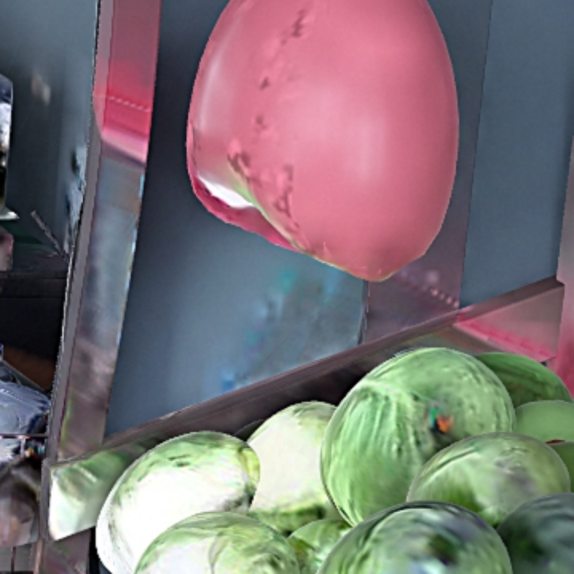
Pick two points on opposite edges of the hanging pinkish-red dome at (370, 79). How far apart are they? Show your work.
True span ~ 18.5 cm
Opposite edges: (218, 19), (458, 115)
Span in pixels = sqrt((458 - 218)**2 + (115 - 19)**2) = 258 px
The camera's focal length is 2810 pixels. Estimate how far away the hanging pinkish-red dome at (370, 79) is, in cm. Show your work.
Depth = focal length * true span / span in pixels = 2810 * 18.5 / 258 = 201.5 cm
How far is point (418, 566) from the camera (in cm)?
172.2
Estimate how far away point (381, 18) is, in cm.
194.8
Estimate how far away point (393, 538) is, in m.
1.742
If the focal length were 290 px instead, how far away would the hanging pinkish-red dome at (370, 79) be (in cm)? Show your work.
Depth = focal length * true span / span in pixels = 290 * 18.5 / 258 = 20.8 cm
